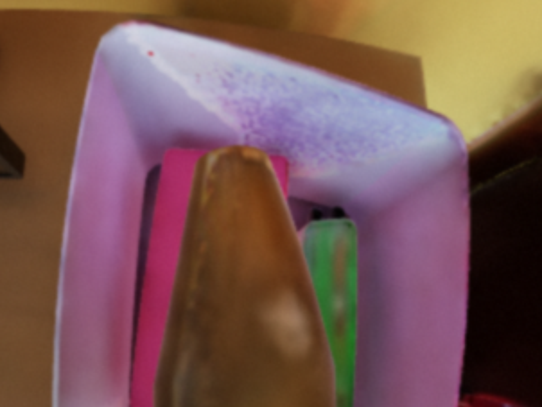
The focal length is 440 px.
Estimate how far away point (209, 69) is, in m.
0.16
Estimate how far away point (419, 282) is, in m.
0.17
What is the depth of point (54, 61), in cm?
24.4
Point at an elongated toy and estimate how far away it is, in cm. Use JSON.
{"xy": [241, 366], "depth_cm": 6.9}
